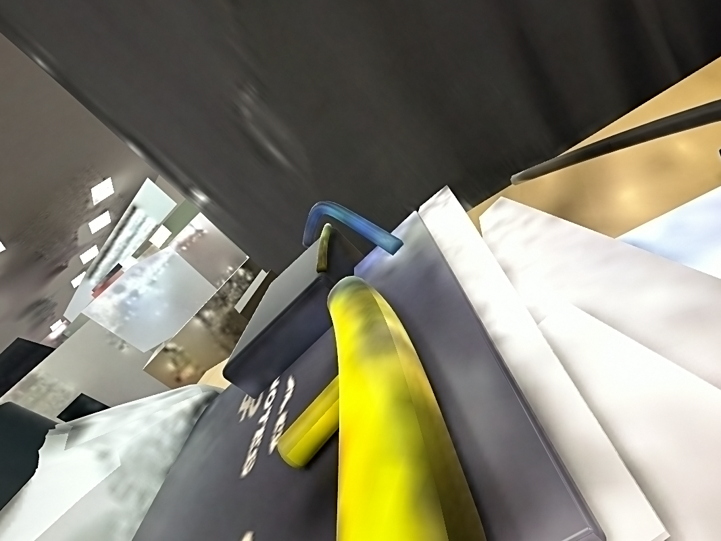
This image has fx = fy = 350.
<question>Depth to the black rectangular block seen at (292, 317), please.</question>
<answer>167 millimetres.</answer>
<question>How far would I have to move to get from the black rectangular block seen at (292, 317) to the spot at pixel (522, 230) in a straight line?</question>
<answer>107 millimetres.</answer>
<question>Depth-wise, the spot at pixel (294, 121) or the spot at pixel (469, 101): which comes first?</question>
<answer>The spot at pixel (469, 101).</answer>
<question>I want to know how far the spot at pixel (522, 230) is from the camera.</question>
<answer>132 millimetres.</answer>
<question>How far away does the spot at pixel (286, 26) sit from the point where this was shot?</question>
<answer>868 millimetres.</answer>
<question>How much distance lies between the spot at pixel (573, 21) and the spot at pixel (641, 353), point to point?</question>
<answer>890 millimetres.</answer>
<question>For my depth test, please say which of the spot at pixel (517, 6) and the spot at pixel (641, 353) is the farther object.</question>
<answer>The spot at pixel (517, 6).</answer>
